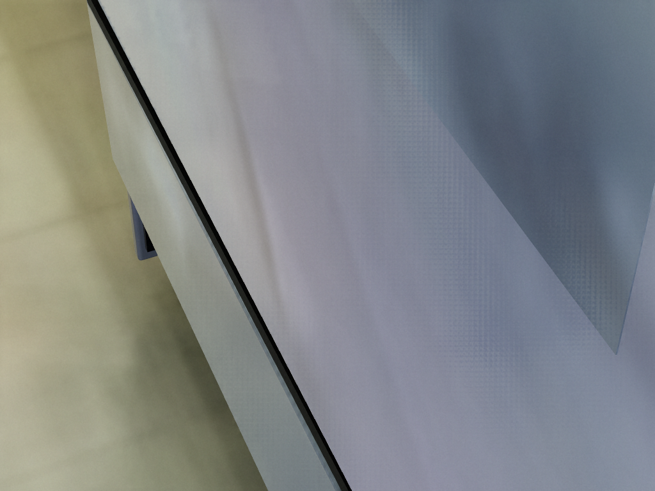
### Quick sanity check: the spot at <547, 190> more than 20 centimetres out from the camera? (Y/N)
Y.

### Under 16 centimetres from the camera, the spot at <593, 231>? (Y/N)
N.

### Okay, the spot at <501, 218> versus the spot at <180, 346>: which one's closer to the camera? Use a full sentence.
Between the spot at <501, 218> and the spot at <180, 346>, the lens is nearest to the spot at <501, 218>.

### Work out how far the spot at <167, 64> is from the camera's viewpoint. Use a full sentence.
The camera sees the spot at <167, 64> at a depth of 72.7 centimetres.

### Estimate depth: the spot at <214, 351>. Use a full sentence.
The spot at <214, 351> has a depth from the camera of 81.6 centimetres.

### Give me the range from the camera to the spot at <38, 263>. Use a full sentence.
The camera is separated from the spot at <38, 263> by 112.1 centimetres.

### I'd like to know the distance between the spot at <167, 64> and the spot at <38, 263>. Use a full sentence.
The 3D distance between the spot at <167, 64> and the spot at <38, 263> comes to 43.3 centimetres.

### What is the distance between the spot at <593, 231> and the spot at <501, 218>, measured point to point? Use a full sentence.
The vector from the spot at <593, 231> to the spot at <501, 218> has a length of 5.2 centimetres.

